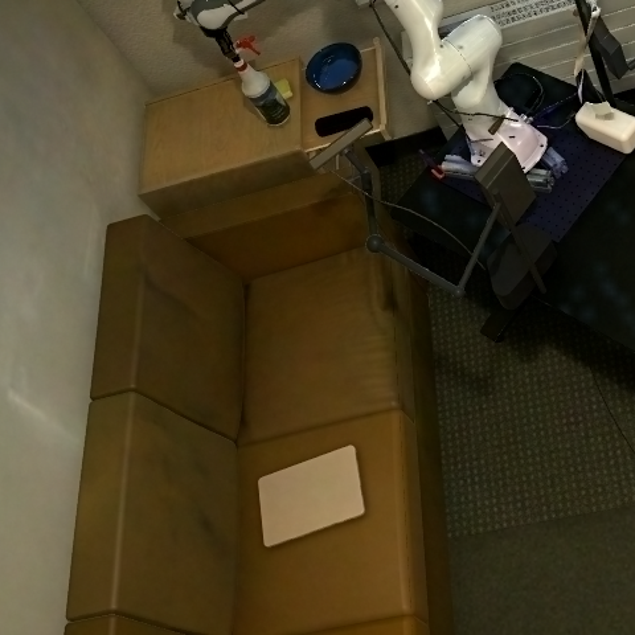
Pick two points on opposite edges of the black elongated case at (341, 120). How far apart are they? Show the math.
Actual size ≈ 18.4 cm
Edge pixels: (314, 129), (372, 112)
Size in the image = √((372 − 314)² + (129 − 112)²) = 60 px
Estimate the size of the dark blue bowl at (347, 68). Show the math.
Actual size ≈ 19.3 cm
Edge pixels: (314, 89), (357, 47)
Size in the image = √((357 − 314)² + (89 − 47)²) = 60 px
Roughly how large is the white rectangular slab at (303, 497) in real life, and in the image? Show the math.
Actual size ≈ 30.7 cm
Edge pixels: (260, 513), (360, 478)
Size in the image = √((360 − 260)² + (513 − 478)²) = 106 px
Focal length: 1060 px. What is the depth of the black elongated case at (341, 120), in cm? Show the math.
Distance = focal length × actual size ÷ size in the image = 1060 × 18.4 ÷ 60 = 325.1 cm
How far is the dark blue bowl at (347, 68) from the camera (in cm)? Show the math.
Distance = focal length × actual size ÷ size in the image = 1060 × 19.3 ÷ 60 = 341.0 cm
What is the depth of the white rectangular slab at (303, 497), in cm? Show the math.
Distance = focal length × actual size ÷ size in the image = 1060 × 30.7 ÷ 106 = 307.0 cm
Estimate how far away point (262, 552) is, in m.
2.917
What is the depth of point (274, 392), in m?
3.156
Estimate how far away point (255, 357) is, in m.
3.249
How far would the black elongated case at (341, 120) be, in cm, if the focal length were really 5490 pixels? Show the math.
Distance = focal length × actual size ÷ size in the image = 5490 × 18.4 ÷ 60 = 1683.6 cm
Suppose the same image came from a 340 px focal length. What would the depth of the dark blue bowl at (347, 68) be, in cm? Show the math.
Distance = focal length × actual size ÷ size in the image = 340 × 19.3 ÷ 60 = 109.4 cm
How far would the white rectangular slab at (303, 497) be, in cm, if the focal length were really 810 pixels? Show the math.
Distance = focal length × actual size ÷ size in the image = 810 × 30.7 ÷ 106 = 234.6 cm
